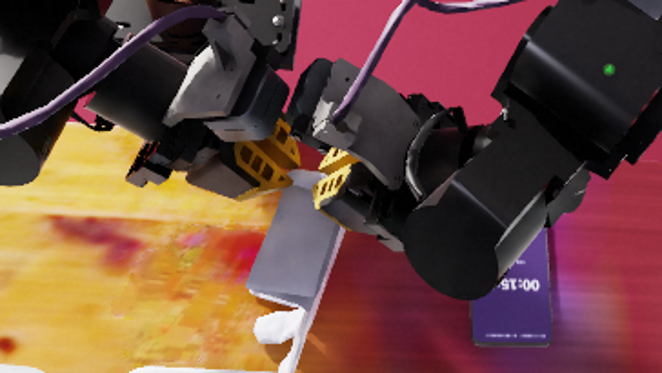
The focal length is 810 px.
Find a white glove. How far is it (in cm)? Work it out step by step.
Pixel: (288, 239)
Opposite edges: (256, 256), (325, 281)
Size in the image = √((325 - 256)² + (281 - 256)²) = 73 px
Physical size ≈ 5.1 cm
Distance = focal length × physical size / size in the image = 810 × 5.1 / 73 = 56.6 cm
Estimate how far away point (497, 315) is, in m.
0.715
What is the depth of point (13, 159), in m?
0.442
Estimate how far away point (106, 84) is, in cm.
49.4
